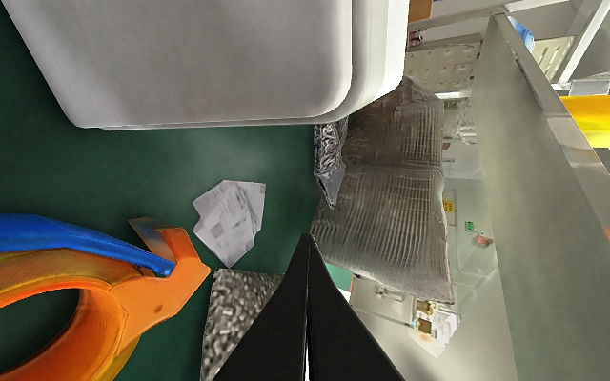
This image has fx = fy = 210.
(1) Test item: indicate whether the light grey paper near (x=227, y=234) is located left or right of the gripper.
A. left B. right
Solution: A
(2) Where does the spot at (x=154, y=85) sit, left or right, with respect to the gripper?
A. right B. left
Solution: B
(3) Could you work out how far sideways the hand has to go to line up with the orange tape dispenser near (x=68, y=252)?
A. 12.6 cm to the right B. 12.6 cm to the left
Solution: B
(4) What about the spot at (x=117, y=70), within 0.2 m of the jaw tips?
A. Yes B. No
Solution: A
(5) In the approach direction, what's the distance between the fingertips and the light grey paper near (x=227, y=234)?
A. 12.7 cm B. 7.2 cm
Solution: A
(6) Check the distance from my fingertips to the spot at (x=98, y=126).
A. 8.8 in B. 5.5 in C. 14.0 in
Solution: B
